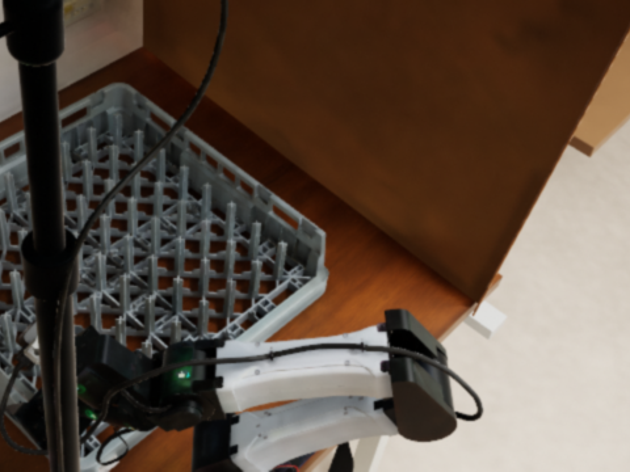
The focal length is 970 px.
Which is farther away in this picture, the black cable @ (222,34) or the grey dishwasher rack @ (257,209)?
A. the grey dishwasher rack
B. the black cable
A
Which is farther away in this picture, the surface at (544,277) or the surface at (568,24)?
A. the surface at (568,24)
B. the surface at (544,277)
B
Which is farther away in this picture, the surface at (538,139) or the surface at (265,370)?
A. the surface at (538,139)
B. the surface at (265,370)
A
